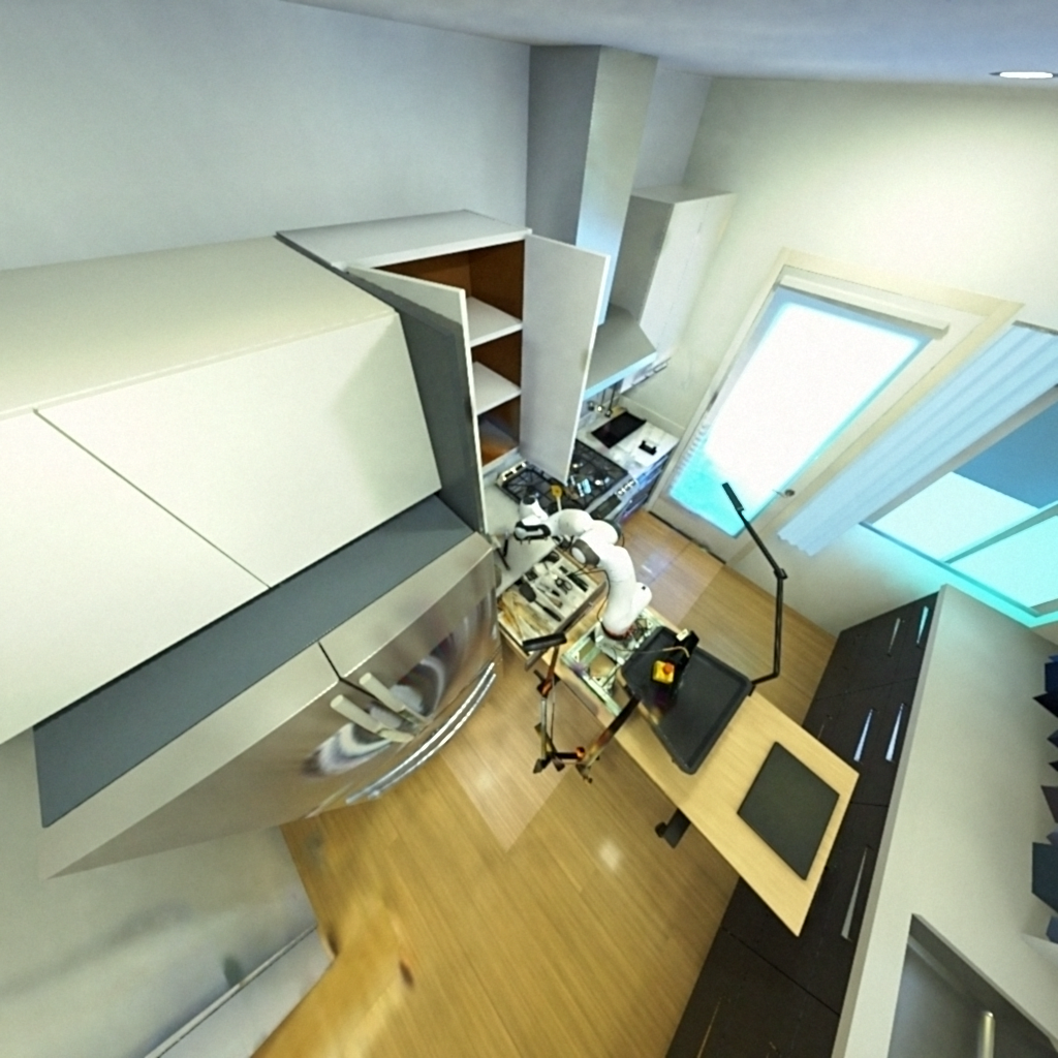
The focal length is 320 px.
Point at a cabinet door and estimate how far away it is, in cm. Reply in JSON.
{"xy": [549, 413], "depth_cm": 134.0}
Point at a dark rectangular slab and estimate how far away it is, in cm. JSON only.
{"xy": [798, 832], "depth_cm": 116.3}
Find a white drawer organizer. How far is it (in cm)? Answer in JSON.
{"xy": [571, 607], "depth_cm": 187.0}
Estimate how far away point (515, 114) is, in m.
1.054
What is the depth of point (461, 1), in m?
0.562
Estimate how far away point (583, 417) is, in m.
2.569
